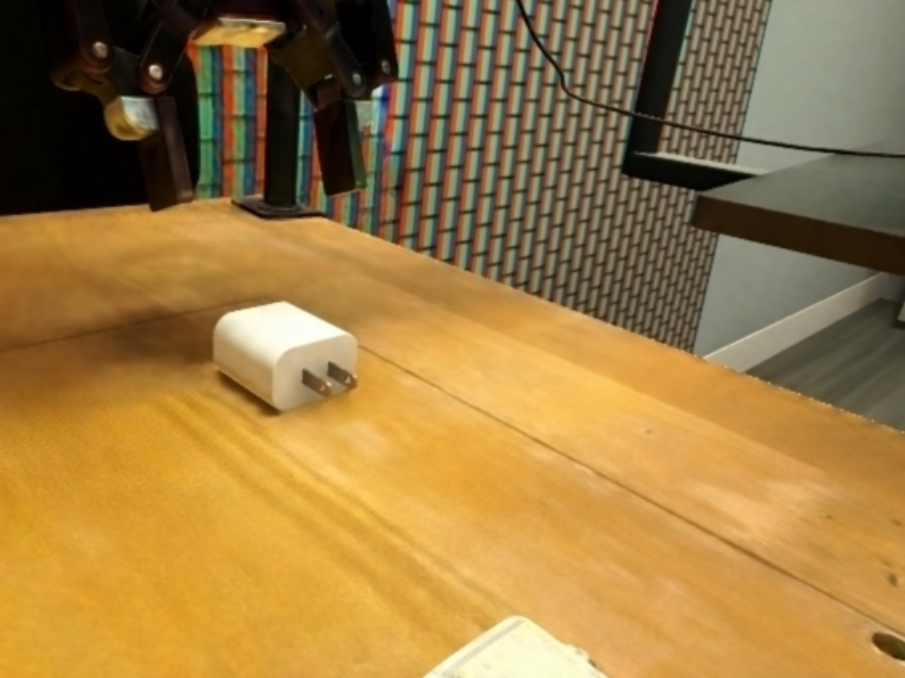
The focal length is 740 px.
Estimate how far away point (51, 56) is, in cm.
24.9
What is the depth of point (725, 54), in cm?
146.5
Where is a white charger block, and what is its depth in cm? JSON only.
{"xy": [289, 336], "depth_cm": 28.3}
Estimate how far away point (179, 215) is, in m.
0.550
